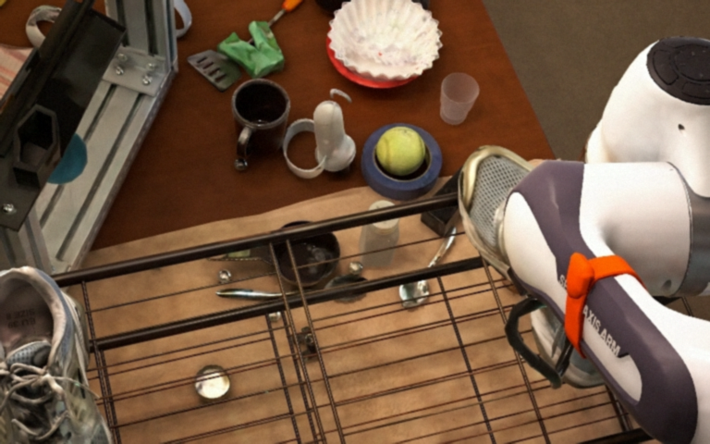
### Guess how far the dark mug at x=258, y=128 is from the lens.
[A] 0.47 metres [B] 1.54 metres [C] 0.85 metres [D] 0.26 metres
[B]

### Guess how far the shoe rack at x=157, y=261 is from the lens.
[A] 0.71 metres [B] 1.96 metres [C] 1.18 metres [D] 3.26 metres
[C]

### Guess how far point x=171, y=106 is from the lens.
[A] 7.27 metres [B] 15.27 metres [C] 1.65 metres [D] 3.46 metres
[C]

### Guess how far the green crumpled cloth at x=256, y=67 is from the lens.
[A] 1.67 metres [B] 0.90 metres [C] 0.48 metres
[A]

### Guess how far the blue ring at x=426, y=183 is from the lens.
[A] 2.39 metres [B] 1.59 metres
[B]

